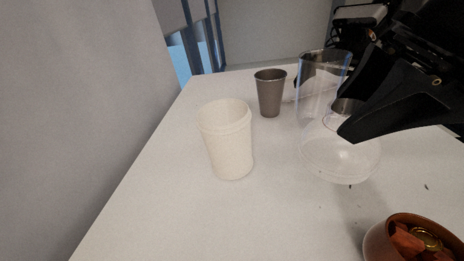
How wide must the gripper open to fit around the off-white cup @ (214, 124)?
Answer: The estimated width of the off-white cup @ (214, 124) is 9.1 centimeters.
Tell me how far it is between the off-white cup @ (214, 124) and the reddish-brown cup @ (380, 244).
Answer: The actual distance between the off-white cup @ (214, 124) and the reddish-brown cup @ (380, 244) is close to 30.4 centimeters.
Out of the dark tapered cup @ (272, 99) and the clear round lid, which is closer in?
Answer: From the camera's viewpoint, the closer of the dark tapered cup @ (272, 99) and the clear round lid is the clear round lid.
